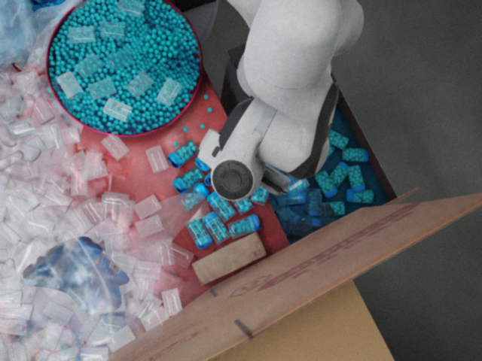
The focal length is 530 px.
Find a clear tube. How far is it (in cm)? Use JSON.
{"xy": [118, 59], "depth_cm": 115.7}
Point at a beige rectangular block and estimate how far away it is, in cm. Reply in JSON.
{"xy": [244, 246], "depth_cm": 114.1}
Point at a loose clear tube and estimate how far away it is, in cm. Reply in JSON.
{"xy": [178, 254], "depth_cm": 114.0}
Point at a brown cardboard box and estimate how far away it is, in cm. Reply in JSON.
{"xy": [322, 259], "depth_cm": 87.0}
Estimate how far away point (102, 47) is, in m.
1.180
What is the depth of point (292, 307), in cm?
63.9
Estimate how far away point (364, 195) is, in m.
1.383
